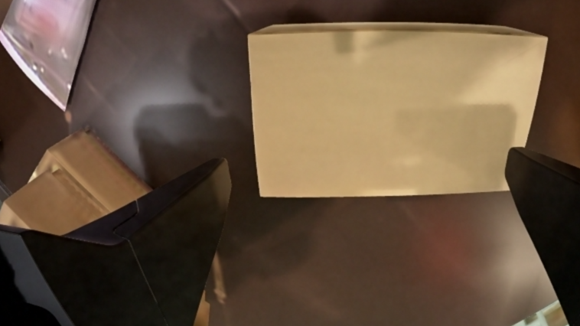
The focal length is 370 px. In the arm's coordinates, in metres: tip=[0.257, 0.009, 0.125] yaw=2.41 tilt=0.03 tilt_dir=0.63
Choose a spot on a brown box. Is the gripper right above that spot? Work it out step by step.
Brown box: at (380, 104)
Where the gripper would land: (360, 102)
Offset right in the picture: about 0.009 m
Offset up in the picture: about -0.001 m
Picture right, in the arm's axes = (cos(yaw), sin(yaw)) = (cos(2.41), sin(2.41)) = (-0.744, 0.668)
Picture up, in the arm's axes = (-sin(yaw), cos(yaw)) = (-0.668, -0.744)
Move = offset right * picture right + offset up * picture up = 0.009 * (-0.744, 0.668) + (-0.001) * (-0.668, -0.744) = (-0.006, 0.007) m
Target = tip + move = (0.257, 0.009) + (-0.006, 0.007) = (0.251, 0.016) m
Length of the move = sqrt((-0.006)^2 + 0.007^2) = 0.009 m
Lined up (within 0.02 m)? 0.009 < 0.02, so yes
